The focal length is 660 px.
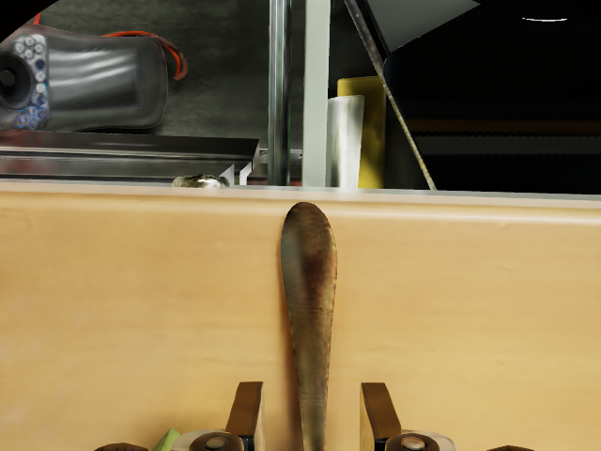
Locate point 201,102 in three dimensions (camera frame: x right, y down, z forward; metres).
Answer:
(-0.169, -0.209, 1.127)

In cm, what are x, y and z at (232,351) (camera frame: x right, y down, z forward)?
(-2.2, 4.1, 21.3)

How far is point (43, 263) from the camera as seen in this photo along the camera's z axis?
0.21m

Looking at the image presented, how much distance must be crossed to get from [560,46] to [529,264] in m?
0.14

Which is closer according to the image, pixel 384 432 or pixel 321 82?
pixel 384 432

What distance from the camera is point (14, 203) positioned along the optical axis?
8.15 inches

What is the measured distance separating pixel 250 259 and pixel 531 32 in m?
0.18

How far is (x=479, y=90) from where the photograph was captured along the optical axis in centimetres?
30.9

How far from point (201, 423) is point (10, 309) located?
0.233 ft

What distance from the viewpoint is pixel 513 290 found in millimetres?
211

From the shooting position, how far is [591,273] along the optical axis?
0.21 meters

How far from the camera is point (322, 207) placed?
0.684 feet

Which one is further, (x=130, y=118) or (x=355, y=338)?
(x=130, y=118)

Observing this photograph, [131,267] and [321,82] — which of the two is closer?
[131,267]

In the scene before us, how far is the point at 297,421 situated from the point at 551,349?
0.09 metres

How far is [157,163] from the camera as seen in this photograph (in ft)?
1.15

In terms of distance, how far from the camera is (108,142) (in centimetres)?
50.2
